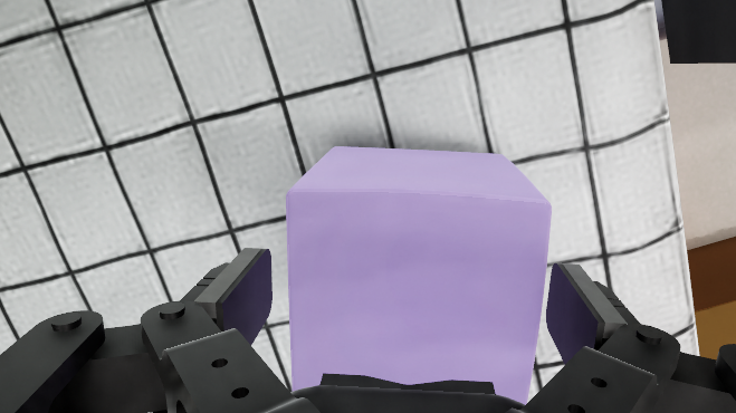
1. How far do the arm's fingertips sit from the point at [212, 6] (cm)? Roughly is fine. Digits only.
12
2. In its own camera frame, must the tool tip rise or drop to point straight at the point at [211, 155]?
up
3. The point at [576, 222] within 5.7 cm of the fingers' ends?
No.
4. how far sideways is the point at [211, 155] from the tool tip
(Unit: cm) Roughly is fine. Digits only. Positive means left.
8
5. Estimate how far from the lens the point at [211, 155] is. (Unit: cm) Roughly is fine. Digits only.
19
